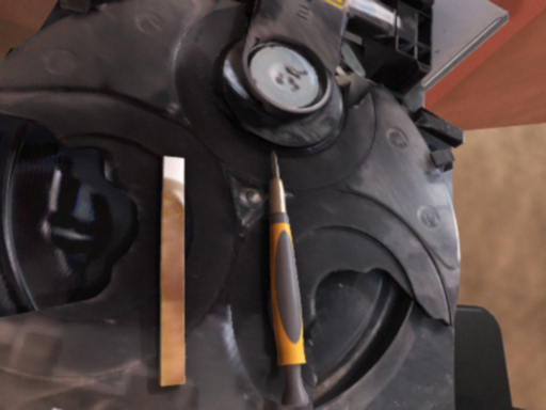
Find the difference in distance from the camera, the point at 122,106 versus the point at 105,369. Round it. Spell it out.
Answer:
Four centimetres.
how far away is the point at 263,312 from the camera in this shot
Round it. Spell it out.
Answer:
Eighteen centimetres.
Please report the distance between the lens and the flat narrow strip at 170,247. Round it. Spell it out.
Answer:
Seventeen centimetres.
What's the distance from my viewpoint to the point at 396,355? Round it. Spell it out.
Answer:
Twenty centimetres.
Okay, the point at 444,349 versus the point at 52,173: which one's closer to the camera?
Answer:
The point at 52,173.
Not the pixel distance, the real one: how far is the point at 263,312 from the flat narrow strip at 170,247? Round it. Spell it out.
Answer:
Five centimetres.
what is distance of the point at 230,335 to the camera
Round it. Spell it out.
Answer:
Seventeen centimetres.
